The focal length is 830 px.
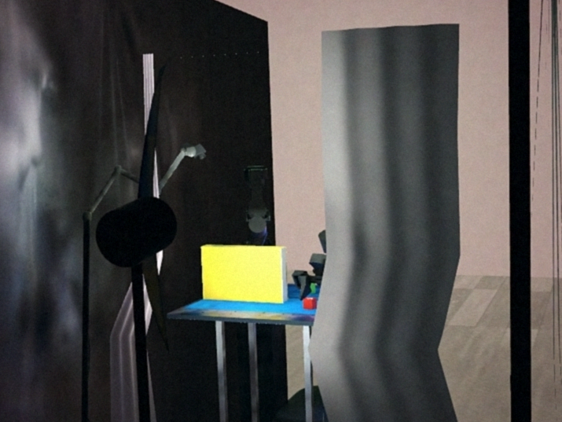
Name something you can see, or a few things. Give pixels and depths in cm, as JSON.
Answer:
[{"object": "yellow box", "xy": [247, 273], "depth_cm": 254.2}]

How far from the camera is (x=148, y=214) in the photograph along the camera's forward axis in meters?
1.72

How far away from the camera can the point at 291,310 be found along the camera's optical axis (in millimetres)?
2402

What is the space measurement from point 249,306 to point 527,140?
1.68 meters

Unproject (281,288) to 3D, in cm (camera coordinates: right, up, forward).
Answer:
(0.0, -23.2, 250.3)

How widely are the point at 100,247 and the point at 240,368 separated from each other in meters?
1.49

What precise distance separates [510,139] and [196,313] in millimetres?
1649

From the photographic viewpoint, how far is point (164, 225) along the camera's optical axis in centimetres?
175.5

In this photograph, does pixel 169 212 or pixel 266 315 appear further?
pixel 266 315

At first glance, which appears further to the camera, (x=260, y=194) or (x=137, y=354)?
(x=260, y=194)

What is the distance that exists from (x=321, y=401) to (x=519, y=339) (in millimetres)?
2375

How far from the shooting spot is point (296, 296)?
102.44 inches

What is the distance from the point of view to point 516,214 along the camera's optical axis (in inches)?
35.01

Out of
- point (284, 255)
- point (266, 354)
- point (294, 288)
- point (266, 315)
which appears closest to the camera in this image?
point (266, 315)

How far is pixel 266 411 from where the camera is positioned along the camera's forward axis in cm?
308.3

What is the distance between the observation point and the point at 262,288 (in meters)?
2.53

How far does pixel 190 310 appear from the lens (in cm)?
246.3

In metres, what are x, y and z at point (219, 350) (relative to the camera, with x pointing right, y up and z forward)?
(-0.186, -0.424, 2.519)
